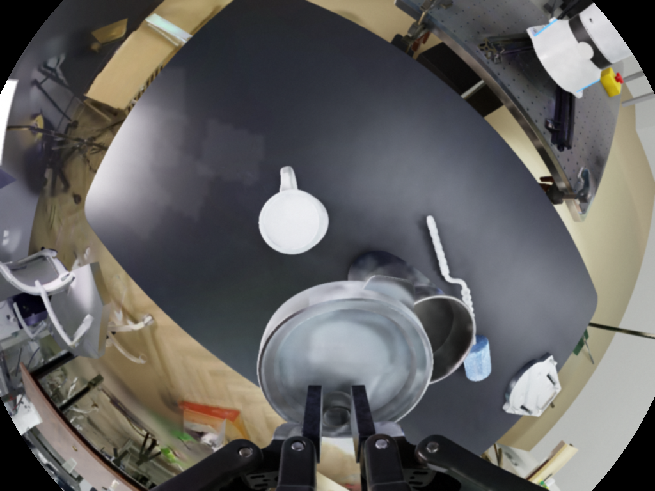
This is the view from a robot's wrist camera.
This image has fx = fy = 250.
To line the gripper up with the white mug at (291, 233) in its own frame, it must move 8 cm up.
Looking down the gripper's axis, the fingertips are behind the white mug at (291, 233) by 16 cm.
Relative to my fingers, the white mug at (291, 233) is on my left.
